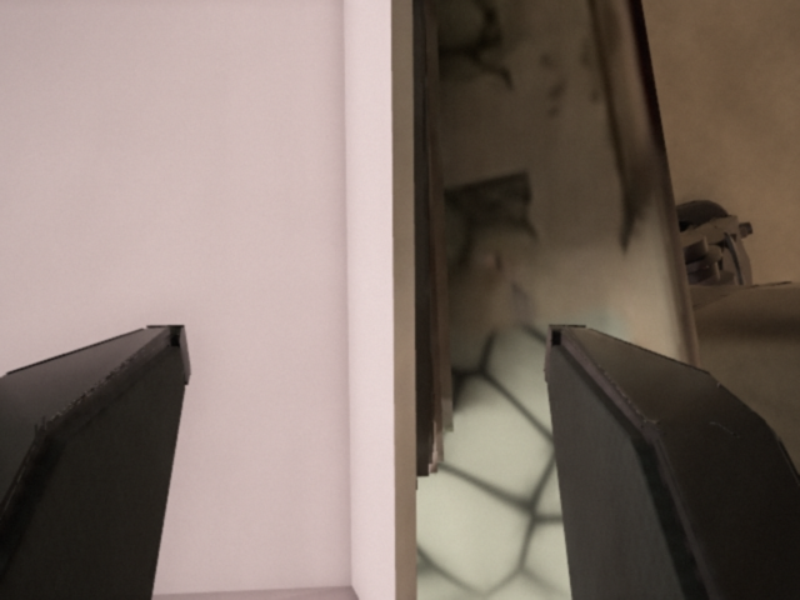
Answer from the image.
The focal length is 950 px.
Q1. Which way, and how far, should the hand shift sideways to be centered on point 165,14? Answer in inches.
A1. For the fingers to line up with point 165,14, the hand should shift 1.0 inches to the left.

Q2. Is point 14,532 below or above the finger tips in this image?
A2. In the image, point 14,532 is below the finger tips.

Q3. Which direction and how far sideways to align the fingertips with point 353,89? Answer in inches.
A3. The lateral offset of point 353,89 from the gripper fingertips is 0.1 inches to the left.

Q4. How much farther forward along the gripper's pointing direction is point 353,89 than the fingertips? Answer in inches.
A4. Moving straight along its axis, the tool tip reaches the level of point 353,89 after 1.6 inches.

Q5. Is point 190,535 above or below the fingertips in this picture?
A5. In the picture, point 190,535 is below the fingertips.

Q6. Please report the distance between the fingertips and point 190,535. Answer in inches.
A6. Right now, point 190,535 is 2.1 inches from the gripper tips.

